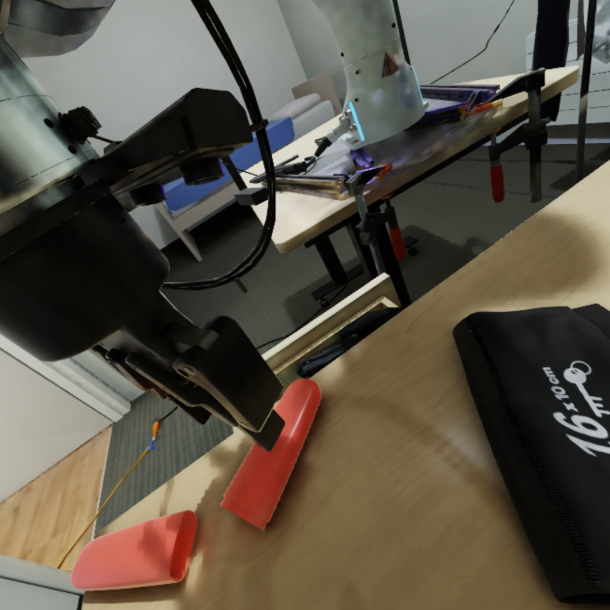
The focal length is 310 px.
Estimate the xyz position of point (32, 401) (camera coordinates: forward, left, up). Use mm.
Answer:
(1543, 1355, -479)

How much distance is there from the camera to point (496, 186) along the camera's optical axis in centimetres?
68.1

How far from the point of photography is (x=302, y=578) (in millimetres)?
189

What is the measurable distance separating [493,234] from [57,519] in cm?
244.6

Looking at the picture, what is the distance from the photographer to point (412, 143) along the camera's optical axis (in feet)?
2.10

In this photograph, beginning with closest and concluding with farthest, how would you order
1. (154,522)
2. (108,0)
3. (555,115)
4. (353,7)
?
(108,0)
(154,522)
(353,7)
(555,115)

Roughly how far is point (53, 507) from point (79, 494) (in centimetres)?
15.3

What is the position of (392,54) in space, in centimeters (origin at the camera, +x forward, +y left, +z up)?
(56.2, -15.9, 45.3)

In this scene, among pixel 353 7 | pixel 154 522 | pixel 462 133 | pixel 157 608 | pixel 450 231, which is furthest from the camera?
pixel 450 231

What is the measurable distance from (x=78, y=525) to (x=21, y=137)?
71.18 inches

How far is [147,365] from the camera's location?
15.5 cm

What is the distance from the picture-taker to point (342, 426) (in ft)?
0.83

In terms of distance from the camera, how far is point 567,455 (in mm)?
160

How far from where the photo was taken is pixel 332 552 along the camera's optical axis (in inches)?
7.58

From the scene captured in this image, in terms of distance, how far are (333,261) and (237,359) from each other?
146.1 centimetres

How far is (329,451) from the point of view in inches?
9.55

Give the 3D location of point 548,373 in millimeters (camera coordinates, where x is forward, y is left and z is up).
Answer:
(197, -157, -44)

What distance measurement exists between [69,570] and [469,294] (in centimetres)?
171.9

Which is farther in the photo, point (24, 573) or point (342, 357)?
point (24, 573)

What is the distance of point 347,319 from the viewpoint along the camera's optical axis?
54.5 cm

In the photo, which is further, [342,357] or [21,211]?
[342,357]

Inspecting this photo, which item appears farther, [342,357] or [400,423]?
[342,357]

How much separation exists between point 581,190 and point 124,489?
69.61 inches
